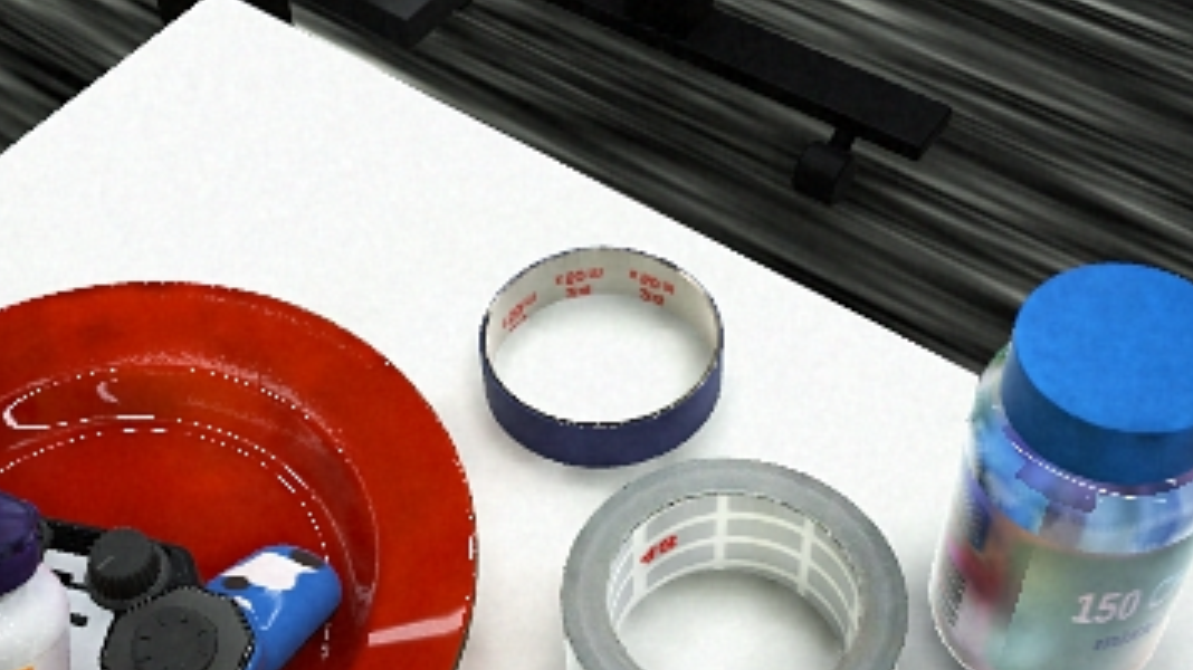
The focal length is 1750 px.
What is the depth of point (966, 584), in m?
0.526
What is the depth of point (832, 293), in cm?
161.9
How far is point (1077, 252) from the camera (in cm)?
162.3
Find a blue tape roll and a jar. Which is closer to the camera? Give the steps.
Blue tape roll: pixel (604, 266), depth ~ 65.3 cm
Jar: pixel (1020, 564), depth ~ 49.6 cm
Comparison: 49.6 < 65.3
Closer to the camera: jar
